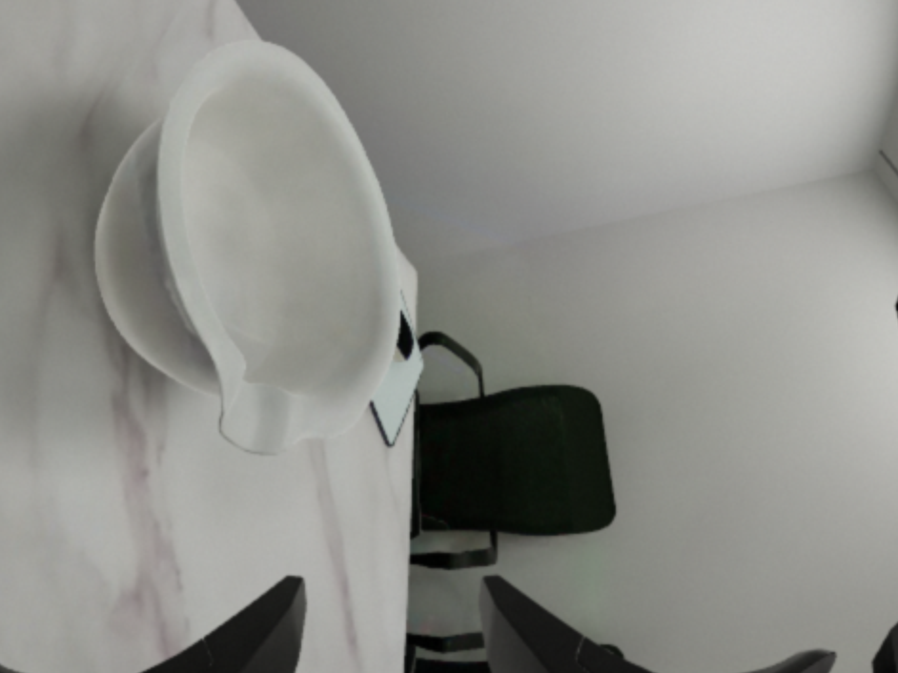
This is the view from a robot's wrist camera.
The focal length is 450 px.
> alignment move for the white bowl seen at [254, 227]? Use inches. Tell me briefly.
Correction is 4.0 in to the left and 4.6 in up.
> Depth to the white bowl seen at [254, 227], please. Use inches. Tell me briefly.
The depth is 12.9 in.
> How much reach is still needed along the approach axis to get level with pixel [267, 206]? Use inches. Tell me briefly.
About 9.2 in, forward only.
